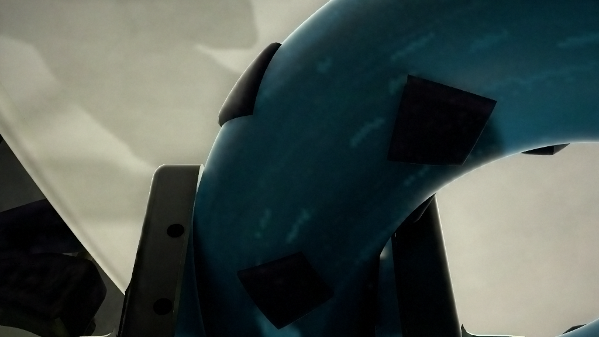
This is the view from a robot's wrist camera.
Distance of pixel (522, 97) from the lens? Tell me briefly.

64mm from the camera.

Pixel (26, 101) or pixel (579, 45): which one is nearer the camera? Answer in a sentence.

The closer one is pixel (579, 45).

Which is closer to the camera if you compare pixel (508, 97) and pixel (493, 194)? Tell me briefly.

Closer: pixel (508, 97)

